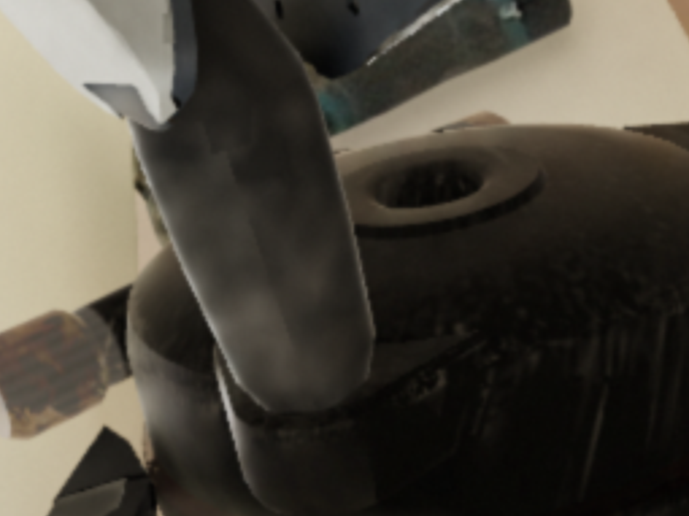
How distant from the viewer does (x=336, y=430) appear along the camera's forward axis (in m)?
0.133

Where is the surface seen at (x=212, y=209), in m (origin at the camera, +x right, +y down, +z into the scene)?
(-0.012, -0.005, 0.121)

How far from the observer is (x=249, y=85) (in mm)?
116

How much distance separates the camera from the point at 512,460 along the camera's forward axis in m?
0.144

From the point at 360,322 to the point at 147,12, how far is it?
0.043 meters

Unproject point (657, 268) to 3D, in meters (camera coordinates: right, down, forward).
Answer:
(0.038, 0.001, 0.152)

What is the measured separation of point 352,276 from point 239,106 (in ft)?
0.076

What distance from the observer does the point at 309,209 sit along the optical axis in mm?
123

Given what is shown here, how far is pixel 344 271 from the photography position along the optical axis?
0.422 feet

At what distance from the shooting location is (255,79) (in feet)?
0.382

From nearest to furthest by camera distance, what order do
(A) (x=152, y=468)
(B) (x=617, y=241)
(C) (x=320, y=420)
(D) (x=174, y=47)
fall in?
(D) (x=174, y=47), (C) (x=320, y=420), (B) (x=617, y=241), (A) (x=152, y=468)

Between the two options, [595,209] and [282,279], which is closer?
[282,279]

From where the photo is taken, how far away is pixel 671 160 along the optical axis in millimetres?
181

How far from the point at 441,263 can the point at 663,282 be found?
2.7 centimetres

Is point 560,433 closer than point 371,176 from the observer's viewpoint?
Yes

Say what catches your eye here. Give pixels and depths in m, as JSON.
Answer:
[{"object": "dark pointed capsule", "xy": [239, 125], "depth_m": 0.116}]

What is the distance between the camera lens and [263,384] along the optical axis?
13.3 cm

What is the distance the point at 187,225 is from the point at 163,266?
62mm
